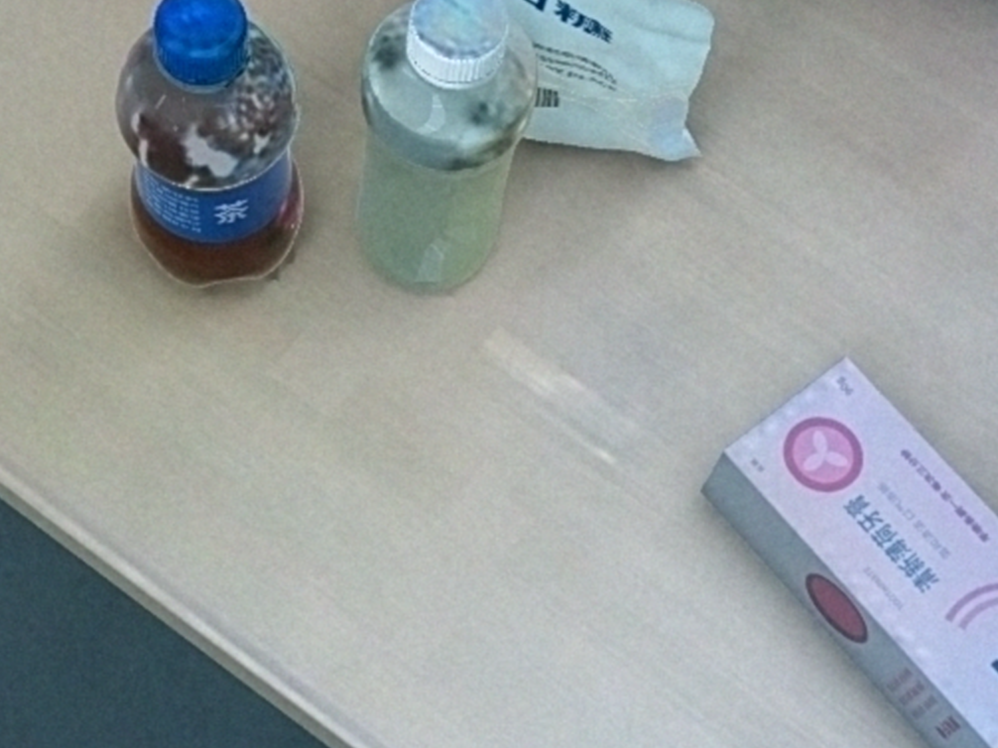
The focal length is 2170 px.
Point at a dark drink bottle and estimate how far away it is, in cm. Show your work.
Pixel: (179, 137)
Edges: (134, 160), (289, 147)
Span in the image = sqrt((289 - 134)**2 + (160 - 147)**2) = 156 px
Physical span ~ 5.2 cm
Distance from the camera = focal length * physical span / span in the image = 2170 * 5.2 / 156 = 72.3 cm
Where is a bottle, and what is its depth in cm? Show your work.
Pixel: (427, 155)
Edges: (365, 137), (511, 159)
Span in the image = sqrt((511 - 365)**2 + (159 - 137)**2) = 148 px
Physical span ~ 5.1 cm
Distance from the camera = focal length * physical span / span in the image = 2170 * 5.1 / 148 = 74.8 cm
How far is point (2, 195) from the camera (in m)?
0.836
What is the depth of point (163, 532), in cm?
78.5
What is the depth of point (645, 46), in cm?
71.0
